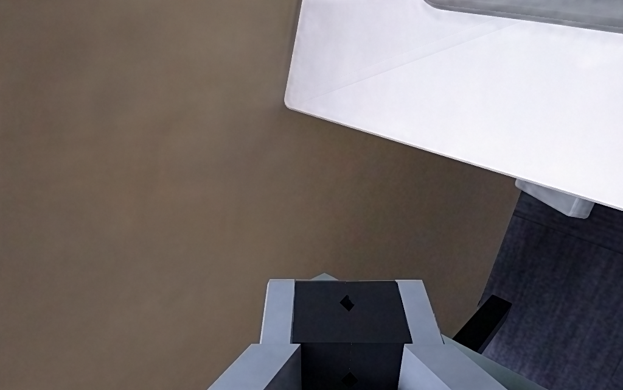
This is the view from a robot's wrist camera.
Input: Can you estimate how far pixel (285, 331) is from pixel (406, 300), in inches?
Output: Close to 0.9 inches.
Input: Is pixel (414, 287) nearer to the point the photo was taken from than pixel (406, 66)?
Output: Yep.
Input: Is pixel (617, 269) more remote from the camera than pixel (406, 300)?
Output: Yep.
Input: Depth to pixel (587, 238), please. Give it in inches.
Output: The depth is 26.8 inches.
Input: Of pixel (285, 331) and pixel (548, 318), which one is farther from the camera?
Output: Pixel (548, 318) is further away.
